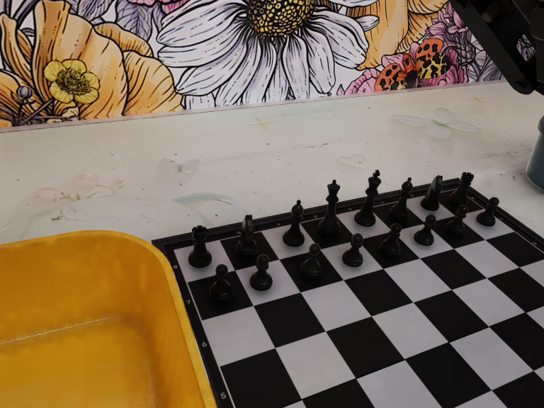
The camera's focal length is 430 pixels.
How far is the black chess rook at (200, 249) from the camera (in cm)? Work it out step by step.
Real size ≈ 3.1 cm
Endpoints: (200, 225), (200, 267)
Size in pixels = 267 - 225 = 42 px
Distance from the camera = focal length · real size / size in pixels = 430 · 3.1 / 42 = 31.7 cm
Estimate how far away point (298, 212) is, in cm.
32.5
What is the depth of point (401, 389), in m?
0.247
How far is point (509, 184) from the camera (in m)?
0.483
